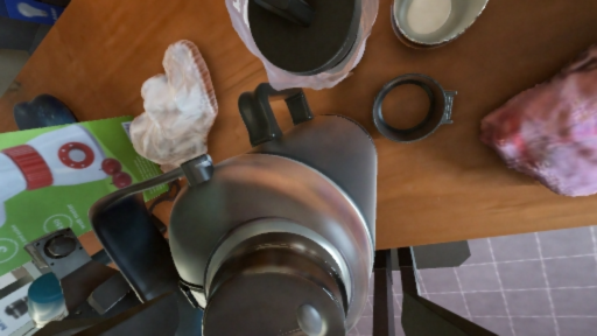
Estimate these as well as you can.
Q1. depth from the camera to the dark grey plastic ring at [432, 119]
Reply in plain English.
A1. It's 26 centimetres away.

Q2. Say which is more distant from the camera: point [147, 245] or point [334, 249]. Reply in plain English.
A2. I think point [147, 245].

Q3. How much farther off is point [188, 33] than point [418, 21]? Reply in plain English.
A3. I'd say 10 centimetres.

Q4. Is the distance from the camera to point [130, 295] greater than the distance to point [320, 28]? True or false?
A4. True

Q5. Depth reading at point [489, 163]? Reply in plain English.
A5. About 27 centimetres.

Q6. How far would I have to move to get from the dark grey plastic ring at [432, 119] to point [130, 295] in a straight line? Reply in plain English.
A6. 37 centimetres

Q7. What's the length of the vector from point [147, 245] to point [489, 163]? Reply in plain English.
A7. Looks like 36 centimetres.

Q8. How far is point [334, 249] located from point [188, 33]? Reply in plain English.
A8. My estimate is 38 centimetres.

